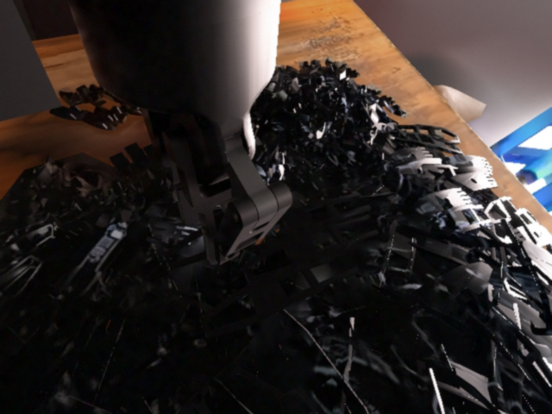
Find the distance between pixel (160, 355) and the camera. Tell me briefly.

Around 18.9 centimeters.

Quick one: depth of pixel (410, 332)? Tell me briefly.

20.6 centimeters or so.

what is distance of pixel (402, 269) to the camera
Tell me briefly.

Roughly 24.4 centimeters.

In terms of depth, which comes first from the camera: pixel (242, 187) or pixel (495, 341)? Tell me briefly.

That would be pixel (242, 187).

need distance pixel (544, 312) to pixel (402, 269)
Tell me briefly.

Just about 10.0 centimeters.

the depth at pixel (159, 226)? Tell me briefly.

Around 25.8 centimeters.

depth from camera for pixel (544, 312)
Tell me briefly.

It's about 23.4 centimeters away.

